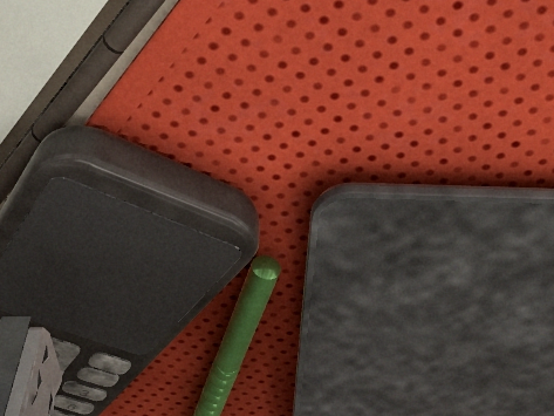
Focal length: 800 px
distance from fingertips to the green craft knife, in cm? roughly 5.7cm
